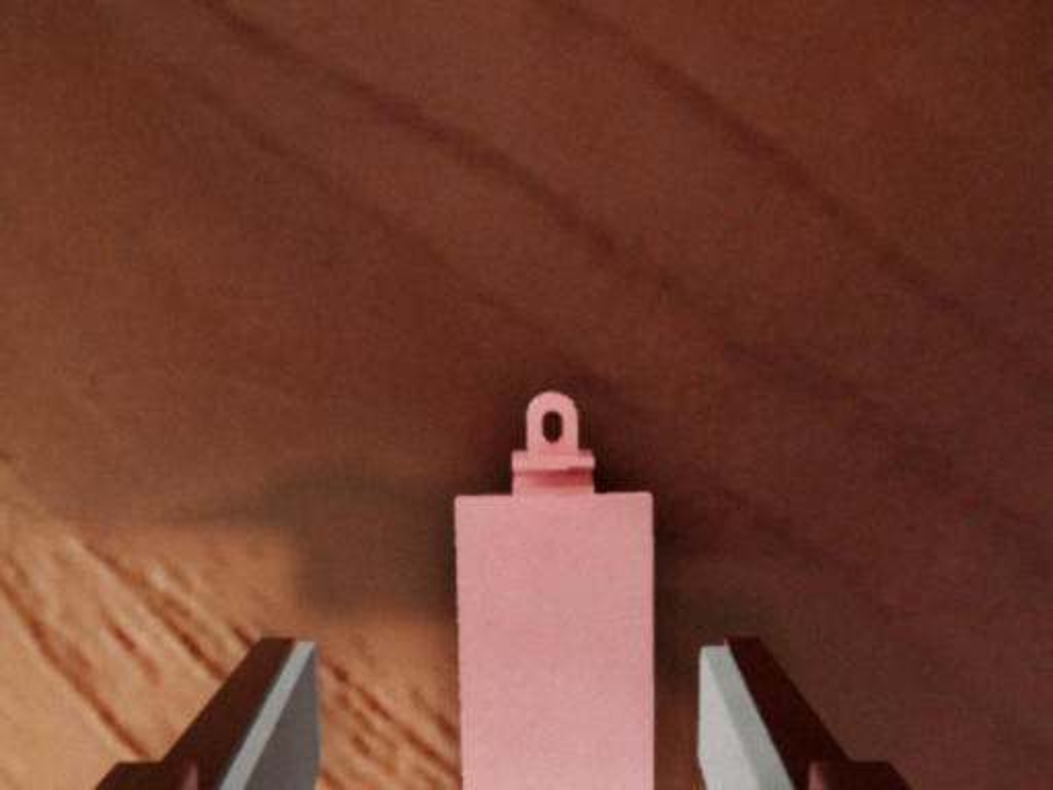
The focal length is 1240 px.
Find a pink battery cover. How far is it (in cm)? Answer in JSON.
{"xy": [556, 665], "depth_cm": 16.1}
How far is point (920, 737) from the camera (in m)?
0.167
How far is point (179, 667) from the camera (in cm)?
16.7
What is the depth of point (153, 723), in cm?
16.7
